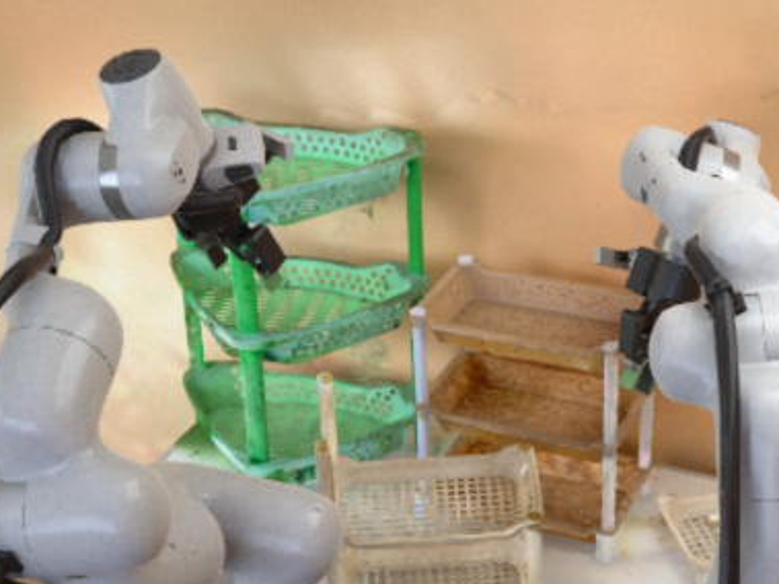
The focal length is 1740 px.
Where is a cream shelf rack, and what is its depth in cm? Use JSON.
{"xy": [521, 552], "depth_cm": 241.7}
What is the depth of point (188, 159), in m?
1.83
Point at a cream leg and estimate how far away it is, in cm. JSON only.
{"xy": [327, 385], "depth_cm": 224.9}
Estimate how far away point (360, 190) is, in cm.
235.3
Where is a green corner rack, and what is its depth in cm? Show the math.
Location: (399, 144)
Opposite edges: (183, 291), (404, 311)
Apparent size = sqrt((404 - 183)**2 + (311 - 291)**2) = 222 px
Physical size ~ 31.6 cm
Distance from the camera = focal length * physical size / apparent size = 1740 * 31.6 / 222 = 247.7 cm
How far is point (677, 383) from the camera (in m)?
1.73
